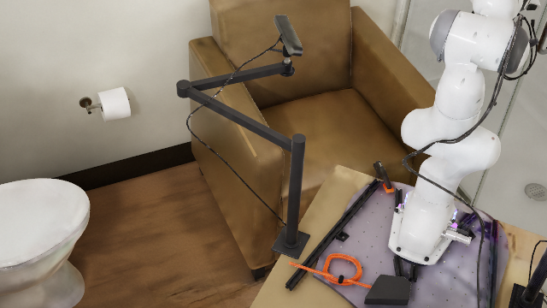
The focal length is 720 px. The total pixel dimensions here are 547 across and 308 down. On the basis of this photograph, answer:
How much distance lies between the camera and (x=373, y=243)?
205.5cm

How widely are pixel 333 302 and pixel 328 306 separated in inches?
0.78

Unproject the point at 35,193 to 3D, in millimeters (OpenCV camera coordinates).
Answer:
(-850, 142, 2573)

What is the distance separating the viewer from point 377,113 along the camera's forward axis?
292.8cm

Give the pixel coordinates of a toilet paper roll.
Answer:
[113,108]

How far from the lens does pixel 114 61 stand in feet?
9.185

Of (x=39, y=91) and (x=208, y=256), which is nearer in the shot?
(x=39, y=91)

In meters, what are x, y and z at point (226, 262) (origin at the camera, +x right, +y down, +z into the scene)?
(-0.191, 0.443, 2.956)

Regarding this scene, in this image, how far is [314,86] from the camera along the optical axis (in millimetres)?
2989

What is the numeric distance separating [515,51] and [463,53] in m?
0.109

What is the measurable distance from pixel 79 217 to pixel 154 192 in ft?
2.367

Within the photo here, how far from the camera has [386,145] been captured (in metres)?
2.785

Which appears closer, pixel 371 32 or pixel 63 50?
pixel 63 50

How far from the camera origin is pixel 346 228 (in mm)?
2090

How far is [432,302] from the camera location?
6.305 ft

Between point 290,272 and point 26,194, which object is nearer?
point 290,272

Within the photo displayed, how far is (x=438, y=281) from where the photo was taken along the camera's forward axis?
1971 mm

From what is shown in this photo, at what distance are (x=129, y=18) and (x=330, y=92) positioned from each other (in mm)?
873
